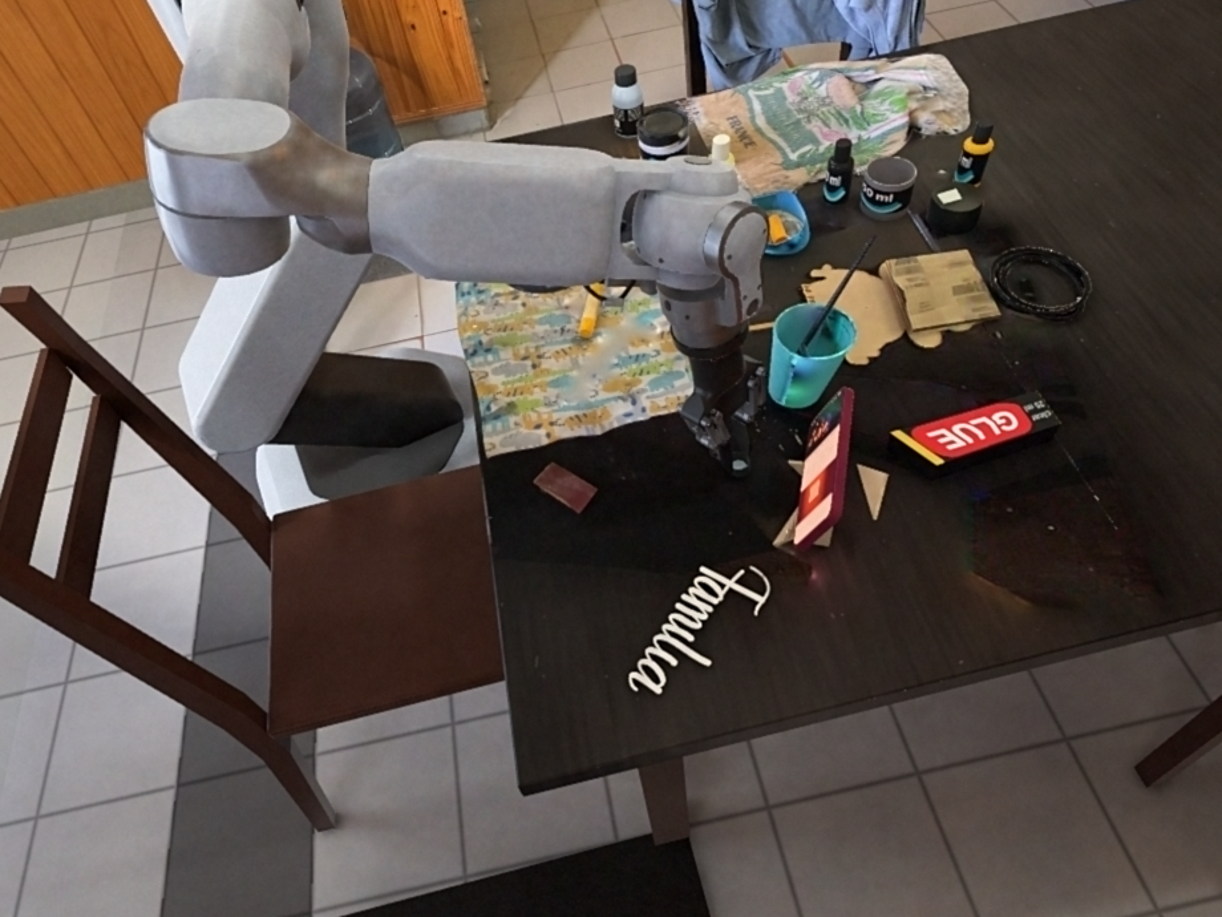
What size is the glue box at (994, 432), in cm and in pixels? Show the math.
Real span: about 15.6 cm
Opposite edges: (900, 459), (1054, 415)
Span in the image = sqrt((1054 - 900)^2 + (459 - 415)^2) = 160 px
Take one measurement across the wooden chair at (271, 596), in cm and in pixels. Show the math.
Real span: about 62.1 cm
Opposite edges: (1, 489), (490, 684)
Span in the image = sqrt((490 - 1)^2 + (684 - 489)^2) = 526 px
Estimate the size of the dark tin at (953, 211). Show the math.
Real span: about 6.9 cm
Opposite edges: (949, 235), (960, 182)
Span in the image = sqrt((960 - 949)^2 + (235 - 182)^2) = 54 px
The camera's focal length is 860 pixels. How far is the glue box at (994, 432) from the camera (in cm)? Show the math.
Depth = focal length * real span / span in the image = 860 * 15.6 / 160 = 83.8 cm
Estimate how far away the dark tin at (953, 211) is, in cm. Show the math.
Depth = focal length * real span / span in the image = 860 * 6.9 / 54 = 109.9 cm
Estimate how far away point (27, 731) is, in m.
1.681
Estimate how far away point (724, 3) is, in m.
1.568
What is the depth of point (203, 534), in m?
1.929
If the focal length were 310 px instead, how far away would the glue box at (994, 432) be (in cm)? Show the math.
Depth = focal length * real span / span in the image = 310 * 15.6 / 160 = 30.2 cm
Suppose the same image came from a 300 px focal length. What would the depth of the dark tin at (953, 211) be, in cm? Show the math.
Depth = focal length * real span / span in the image = 300 * 6.9 / 54 = 38.3 cm
